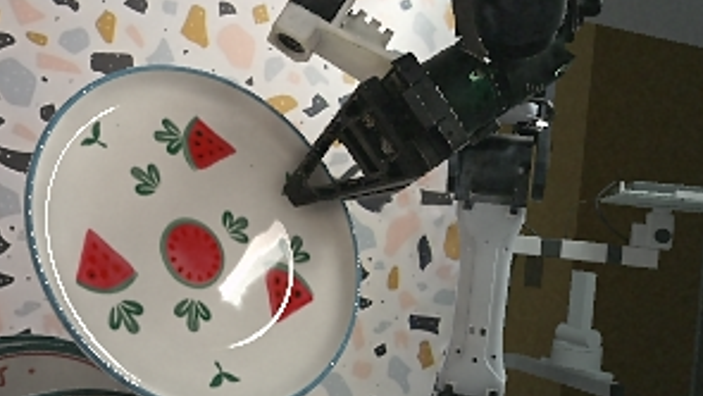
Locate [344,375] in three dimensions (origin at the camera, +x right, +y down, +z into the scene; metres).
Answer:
(-0.012, 0.253, 1.195)

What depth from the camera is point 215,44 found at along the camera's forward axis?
1.122 m

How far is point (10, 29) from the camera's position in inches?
38.61

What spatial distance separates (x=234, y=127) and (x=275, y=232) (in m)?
0.070

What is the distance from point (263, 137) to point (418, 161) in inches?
3.79

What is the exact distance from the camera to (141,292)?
1.405 feet

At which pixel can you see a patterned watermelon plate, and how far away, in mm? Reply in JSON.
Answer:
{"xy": [139, 237], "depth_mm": 440}

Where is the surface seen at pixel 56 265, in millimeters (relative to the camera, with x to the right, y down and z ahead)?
(-147, 34, 400)

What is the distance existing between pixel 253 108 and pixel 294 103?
2.177 feet

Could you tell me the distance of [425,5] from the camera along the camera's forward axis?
1.288 m

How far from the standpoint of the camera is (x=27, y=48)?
39.02 inches

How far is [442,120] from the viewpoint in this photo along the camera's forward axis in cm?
50.0

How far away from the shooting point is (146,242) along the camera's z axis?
0.442m

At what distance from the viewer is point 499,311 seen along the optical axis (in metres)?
0.832

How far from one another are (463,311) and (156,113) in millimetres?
451
